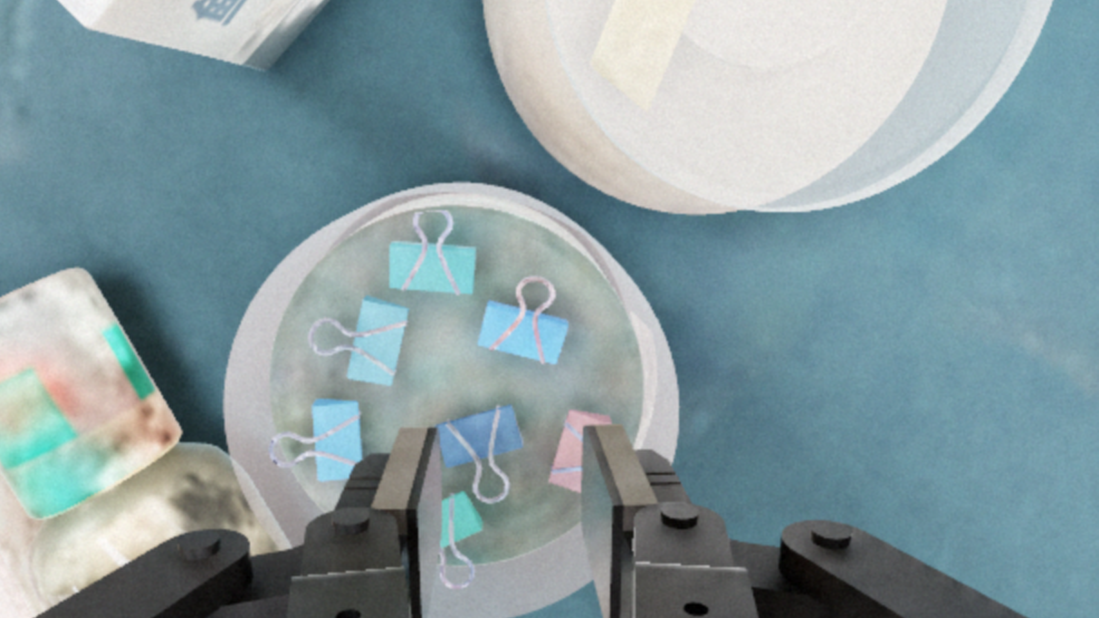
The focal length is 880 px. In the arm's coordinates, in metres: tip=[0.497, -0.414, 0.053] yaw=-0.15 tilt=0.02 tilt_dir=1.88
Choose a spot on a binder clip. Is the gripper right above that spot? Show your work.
Binder clip: at (516, 337)
Where the gripper would land: (510, 395)
Error right in the picture: about 0.002 m
Error up in the picture: about 0.015 m
Picture right, in the arm's axes = (cos(yaw), sin(yaw)) = (cos(-0.15), sin(-0.15)) = (0.989, -0.149)
Picture up, in the arm's axes = (-sin(yaw), cos(yaw)) = (0.149, 0.989)
Move = error right * picture right + error up * picture up = 0.002 * (0.989, -0.149) + 0.015 * (0.149, 0.989) = (0.004, 0.015) m
Target = tip + move = (0.497, -0.414) + (0.004, 0.015) = (0.501, -0.399) m
Length of the move = sqrt(0.004^2 + 0.015^2) = 0.016 m
Lined up (within 0.02 m)? 0.016 < 0.02, so yes
